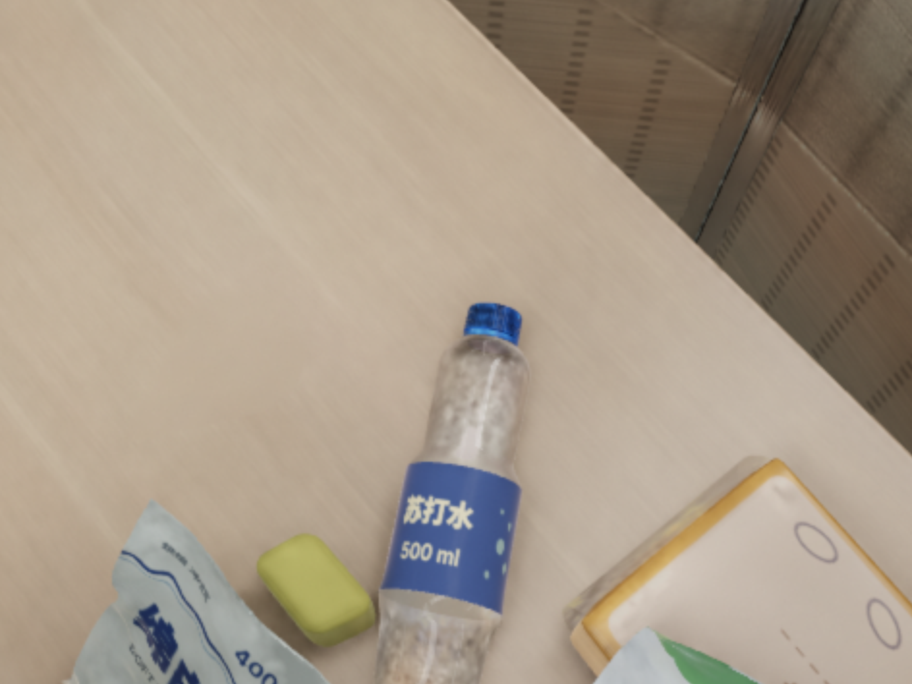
The span of the yellow sponge from edge to edge is 0.03 meters.
From the lens, the white blue sugar bag at 188,640 is about 0.63 meters away.
Straight-line distance, the clear bottle at 453,623 to the white blue sugar bag at 188,640: 0.14 meters.
